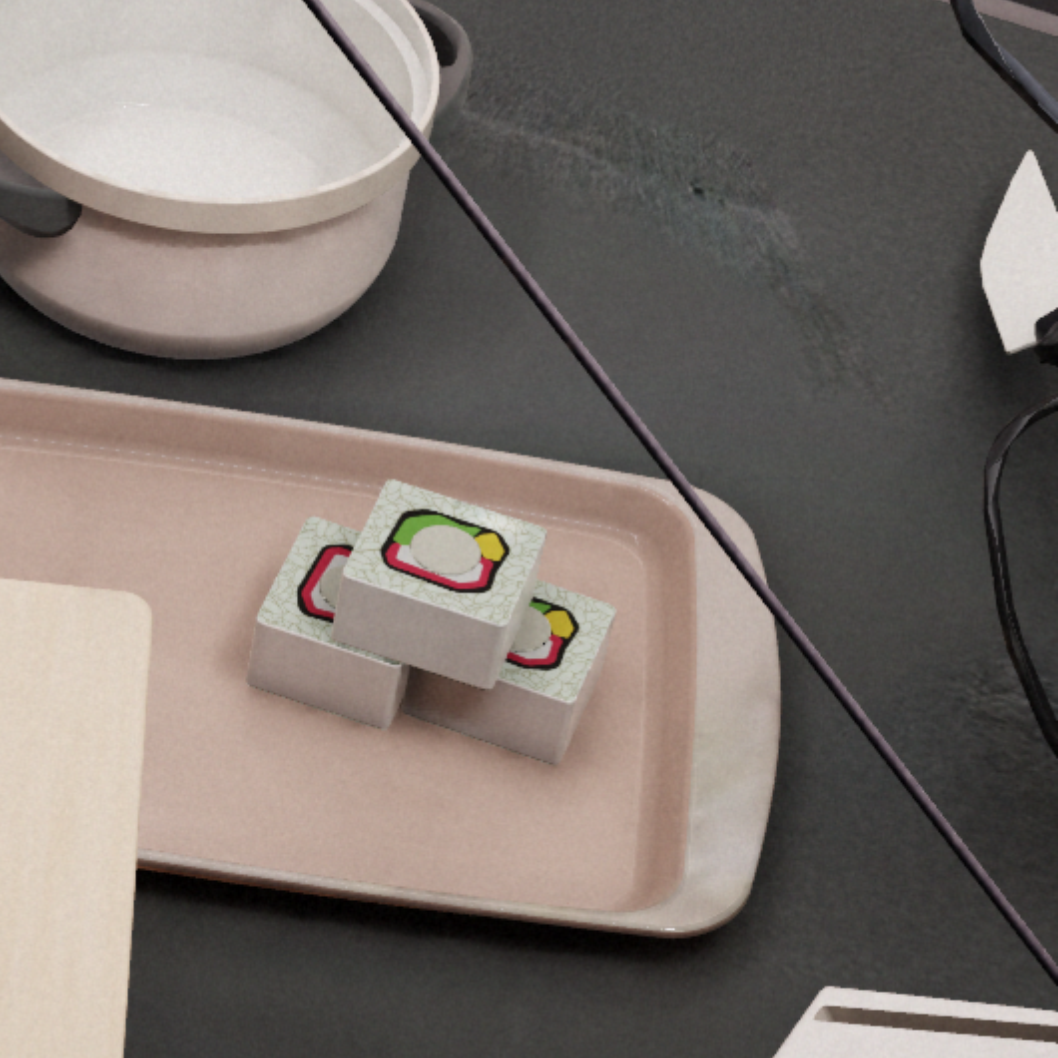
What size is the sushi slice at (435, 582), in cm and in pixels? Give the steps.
True size ~ 4.3 cm
Opposite edges: (349, 555), (525, 612)
Size in the image = sqrt((525 - 349)**2 + (612 - 555)**2) = 185 px
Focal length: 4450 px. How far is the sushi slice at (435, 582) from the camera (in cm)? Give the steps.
Distance from the camera = focal length * true size / size in the image = 4450 * 4.3 / 185 = 103.4 cm
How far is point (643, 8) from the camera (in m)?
1.226
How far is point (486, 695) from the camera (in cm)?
100.0
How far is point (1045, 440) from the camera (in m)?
1.116
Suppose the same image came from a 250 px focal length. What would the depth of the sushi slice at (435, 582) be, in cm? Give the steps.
Distance from the camera = focal length * true size / size in the image = 250 * 4.3 / 185 = 5.8 cm
